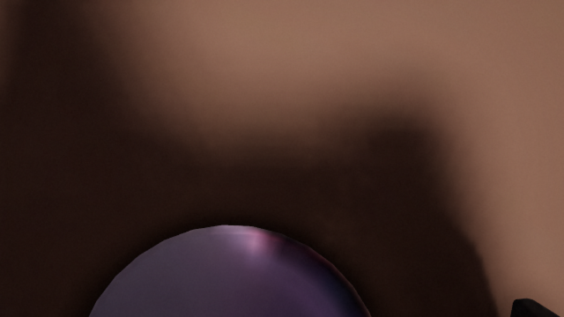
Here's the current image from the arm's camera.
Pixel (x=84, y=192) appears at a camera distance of 124 millimetres.
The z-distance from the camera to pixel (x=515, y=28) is 130 millimetres.
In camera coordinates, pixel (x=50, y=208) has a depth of 123 millimetres.
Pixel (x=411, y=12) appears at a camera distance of 131 millimetres.
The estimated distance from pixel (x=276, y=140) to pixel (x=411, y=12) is 40 millimetres.
